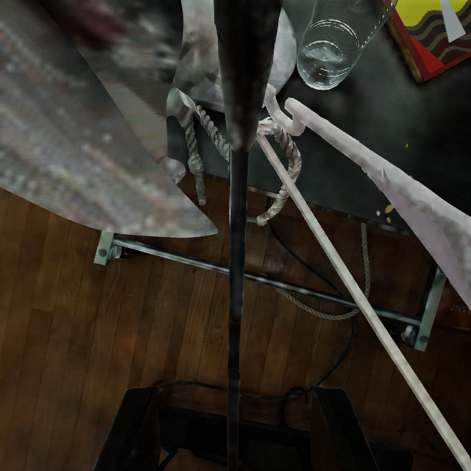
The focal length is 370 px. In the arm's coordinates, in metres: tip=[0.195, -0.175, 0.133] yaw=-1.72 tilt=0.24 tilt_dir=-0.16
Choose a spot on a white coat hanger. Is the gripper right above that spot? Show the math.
White coat hanger: pixel (416, 204)
Spot straight below the gripper: (235, 330)
Error right in the picture ~ 0.055 m
Error up in the picture ~ 0.056 m
Picture right, in the arm's axes = (cos(yaw), sin(yaw)) = (cos(-1.72), sin(-1.72)) = (-0.149, -0.989)
Picture up, in the arm's axes = (-sin(yaw), cos(yaw)) = (0.989, -0.149)
Move = error right * picture right + error up * picture up = 0.055 * (-0.149, -0.989) + 0.056 * (0.989, -0.149) = (0.047, -0.063) m
Goal = tip + move = (0.195, -0.175) + (0.047, -0.063) = (0.242, -0.238) m
Distance to move = sqrt(0.047**2 + (-0.063)**2) = 0.079 m
Lined up (within 0.02 m)? 0.079 >= 0.02, so no
